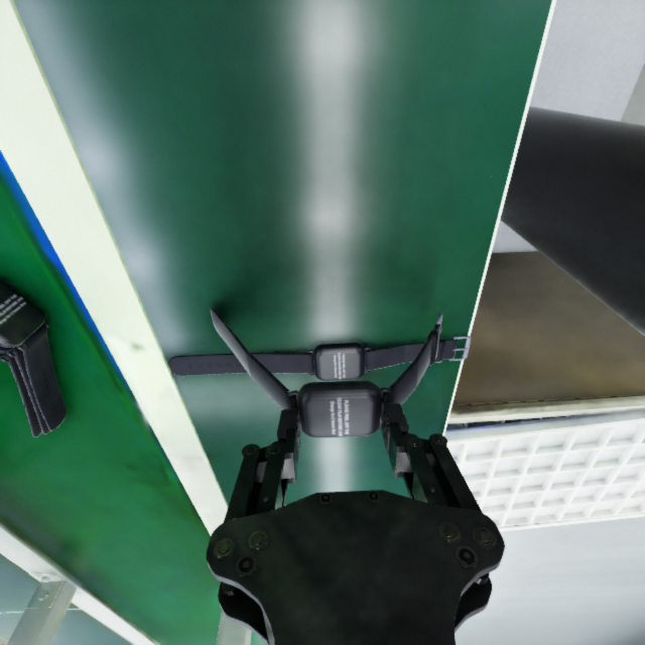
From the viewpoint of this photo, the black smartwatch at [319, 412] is 17.1 cm away.
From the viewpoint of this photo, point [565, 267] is 31.2 cm away.
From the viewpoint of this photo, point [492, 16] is 16.3 cm away.
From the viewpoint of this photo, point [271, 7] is 15.9 cm away.
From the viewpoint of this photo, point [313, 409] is 17.0 cm away.
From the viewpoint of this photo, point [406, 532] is 10.7 cm away.
